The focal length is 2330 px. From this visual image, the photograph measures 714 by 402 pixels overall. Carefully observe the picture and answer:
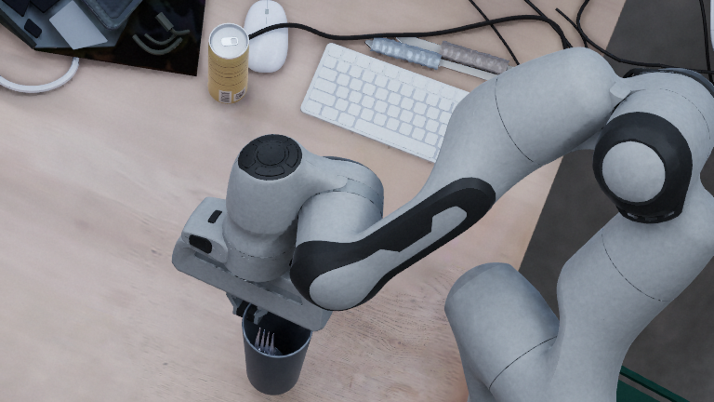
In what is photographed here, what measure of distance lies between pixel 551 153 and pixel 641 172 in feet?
0.463

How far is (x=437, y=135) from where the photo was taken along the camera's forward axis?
313.4 centimetres

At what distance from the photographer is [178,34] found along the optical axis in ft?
10.318

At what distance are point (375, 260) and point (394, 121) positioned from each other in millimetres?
612

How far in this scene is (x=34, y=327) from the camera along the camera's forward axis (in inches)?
117.76

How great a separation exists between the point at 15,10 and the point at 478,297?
0.857 metres

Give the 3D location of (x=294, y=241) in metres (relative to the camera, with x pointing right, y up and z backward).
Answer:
(-0.072, -0.046, -2.683)

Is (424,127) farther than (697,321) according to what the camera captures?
No

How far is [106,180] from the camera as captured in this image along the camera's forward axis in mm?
3084

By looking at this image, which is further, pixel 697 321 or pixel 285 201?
pixel 697 321

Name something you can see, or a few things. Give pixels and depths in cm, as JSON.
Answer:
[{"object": "white computer mouse", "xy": [262, 51], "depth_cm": 315.6}, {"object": "yellow can", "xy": [223, 83], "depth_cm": 308.5}, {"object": "white keyboard", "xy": [419, 121], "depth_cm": 314.1}, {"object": "knife", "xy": [412, 56], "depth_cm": 317.9}]

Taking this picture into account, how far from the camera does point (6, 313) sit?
2997 millimetres

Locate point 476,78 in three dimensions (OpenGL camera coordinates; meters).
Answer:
(0.163, 0.167, -3.183)

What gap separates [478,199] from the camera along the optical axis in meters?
2.506

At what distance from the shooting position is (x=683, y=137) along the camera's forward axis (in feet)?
7.865

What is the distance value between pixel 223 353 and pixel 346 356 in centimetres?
15.8

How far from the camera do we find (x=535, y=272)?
12.723 ft

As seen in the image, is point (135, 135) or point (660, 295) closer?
point (660, 295)
